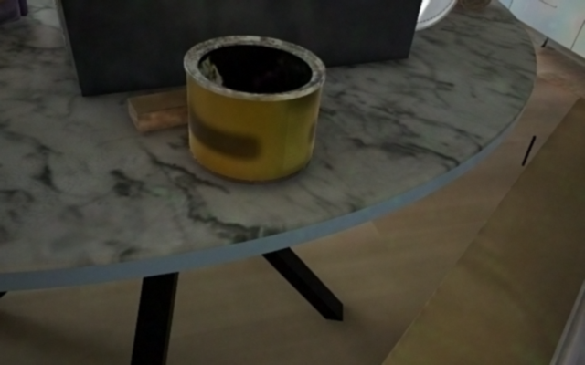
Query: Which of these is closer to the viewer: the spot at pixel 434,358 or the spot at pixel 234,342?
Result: the spot at pixel 434,358
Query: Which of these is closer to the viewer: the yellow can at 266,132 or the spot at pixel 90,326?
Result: the yellow can at 266,132
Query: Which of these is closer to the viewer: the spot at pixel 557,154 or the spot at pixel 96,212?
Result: the spot at pixel 96,212
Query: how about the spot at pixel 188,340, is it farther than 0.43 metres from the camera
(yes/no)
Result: yes
